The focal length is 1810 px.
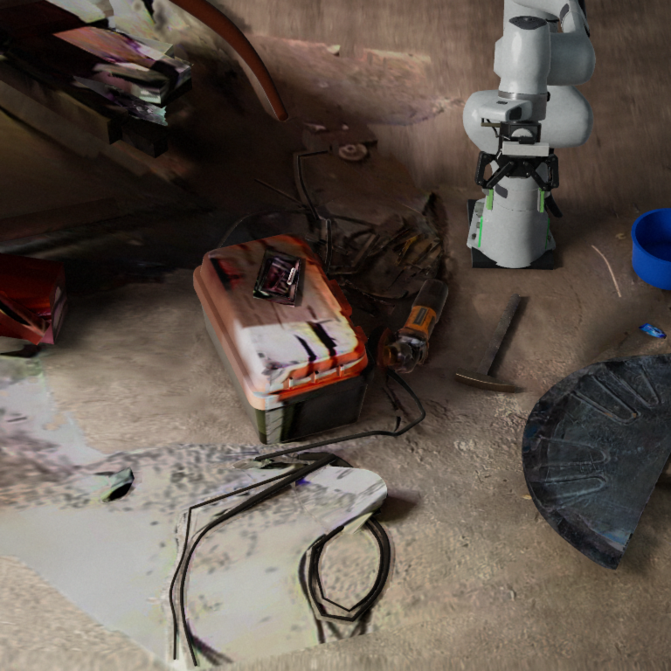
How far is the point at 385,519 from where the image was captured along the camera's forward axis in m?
3.293

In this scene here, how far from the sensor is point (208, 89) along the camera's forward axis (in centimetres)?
421.5

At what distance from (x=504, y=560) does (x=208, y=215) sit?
109.3 centimetres

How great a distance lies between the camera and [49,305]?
3.516m

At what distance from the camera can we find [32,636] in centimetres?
307.8

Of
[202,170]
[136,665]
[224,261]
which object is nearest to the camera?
[136,665]

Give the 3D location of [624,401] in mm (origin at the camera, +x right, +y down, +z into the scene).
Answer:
(555, 127, 3480)

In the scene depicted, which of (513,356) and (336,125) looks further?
(336,125)

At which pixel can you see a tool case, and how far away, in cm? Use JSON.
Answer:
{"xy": [322, 390], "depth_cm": 333.7}

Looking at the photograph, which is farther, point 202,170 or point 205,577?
point 202,170

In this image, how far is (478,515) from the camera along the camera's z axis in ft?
10.853

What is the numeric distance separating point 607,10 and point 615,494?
164.6cm

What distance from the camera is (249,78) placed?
425.3 centimetres

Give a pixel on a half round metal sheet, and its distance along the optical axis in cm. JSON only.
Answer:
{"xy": [568, 431], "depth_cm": 341.3}

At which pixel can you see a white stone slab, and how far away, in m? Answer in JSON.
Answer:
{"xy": [344, 492], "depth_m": 3.304}

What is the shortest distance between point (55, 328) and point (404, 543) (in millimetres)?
847

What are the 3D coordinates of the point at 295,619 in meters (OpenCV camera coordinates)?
(-0.069, 0.489, 3.124)

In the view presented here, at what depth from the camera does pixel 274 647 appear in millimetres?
3079

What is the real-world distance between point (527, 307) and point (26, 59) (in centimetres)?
127.4

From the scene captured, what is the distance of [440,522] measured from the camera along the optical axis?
3.293 metres
